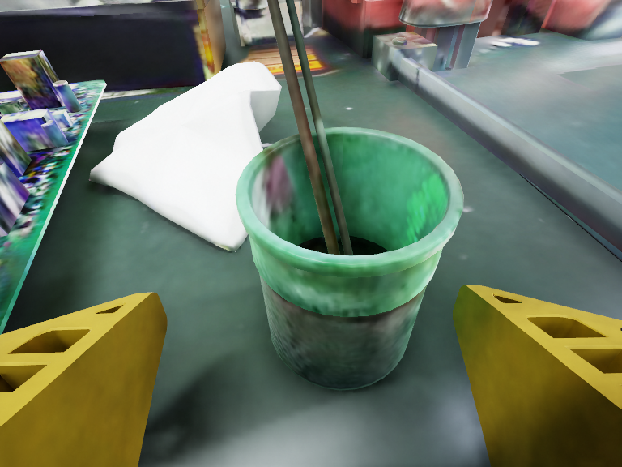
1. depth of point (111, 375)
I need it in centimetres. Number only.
6.9
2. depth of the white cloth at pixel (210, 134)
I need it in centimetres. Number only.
19.6
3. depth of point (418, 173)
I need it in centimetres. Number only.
9.4
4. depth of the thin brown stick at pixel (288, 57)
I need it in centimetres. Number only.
9.0
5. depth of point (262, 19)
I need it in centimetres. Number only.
39.1
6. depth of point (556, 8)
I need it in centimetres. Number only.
39.8
